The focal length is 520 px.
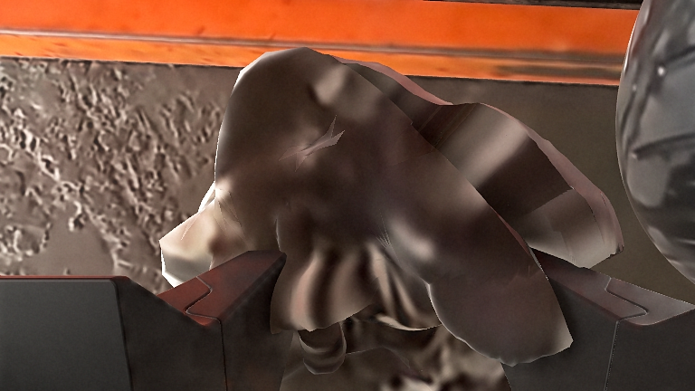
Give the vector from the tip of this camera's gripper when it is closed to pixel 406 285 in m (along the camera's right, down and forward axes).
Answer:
(0.004, 0.002, -0.021)

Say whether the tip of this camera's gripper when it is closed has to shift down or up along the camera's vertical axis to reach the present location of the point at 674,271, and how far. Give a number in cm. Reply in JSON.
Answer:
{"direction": "down", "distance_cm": 3.4}

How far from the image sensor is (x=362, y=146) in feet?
0.34

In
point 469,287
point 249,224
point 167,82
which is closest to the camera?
point 469,287

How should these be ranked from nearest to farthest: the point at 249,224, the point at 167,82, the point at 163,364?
1. the point at 163,364
2. the point at 249,224
3. the point at 167,82

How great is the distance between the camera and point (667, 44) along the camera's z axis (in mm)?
165

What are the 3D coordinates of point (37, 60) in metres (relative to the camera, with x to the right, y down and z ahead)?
(-0.217, -0.095, 0.362)

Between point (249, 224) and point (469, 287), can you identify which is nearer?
point (469, 287)

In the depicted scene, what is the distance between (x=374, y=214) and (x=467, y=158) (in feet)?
0.09

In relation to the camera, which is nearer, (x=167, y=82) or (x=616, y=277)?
(x=616, y=277)

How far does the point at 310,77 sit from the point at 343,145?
25 millimetres

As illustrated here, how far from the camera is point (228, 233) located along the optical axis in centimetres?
10.2

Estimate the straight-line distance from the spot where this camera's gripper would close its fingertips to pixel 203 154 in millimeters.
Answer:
260

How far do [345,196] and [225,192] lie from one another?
0.03m

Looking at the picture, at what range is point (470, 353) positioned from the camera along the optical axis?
0.12 meters

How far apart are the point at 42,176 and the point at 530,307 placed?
361 millimetres

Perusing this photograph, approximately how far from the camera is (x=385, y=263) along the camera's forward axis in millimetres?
98

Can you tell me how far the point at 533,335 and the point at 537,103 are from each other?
310mm

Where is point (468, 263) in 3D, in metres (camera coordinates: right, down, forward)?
(0.020, 0.011, 0.084)

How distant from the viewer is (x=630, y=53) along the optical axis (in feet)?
0.63

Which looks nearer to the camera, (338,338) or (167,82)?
(338,338)

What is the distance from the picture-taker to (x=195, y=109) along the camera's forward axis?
14.00 inches

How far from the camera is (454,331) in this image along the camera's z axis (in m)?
0.08

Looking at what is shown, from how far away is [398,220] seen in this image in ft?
0.30

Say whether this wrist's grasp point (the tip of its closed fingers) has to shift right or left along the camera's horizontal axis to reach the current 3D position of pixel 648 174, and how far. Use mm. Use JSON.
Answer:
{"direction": "right", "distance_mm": 110}

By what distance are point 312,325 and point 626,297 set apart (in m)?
0.05

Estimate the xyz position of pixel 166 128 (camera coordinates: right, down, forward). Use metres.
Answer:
(-0.123, -0.046, 0.354)
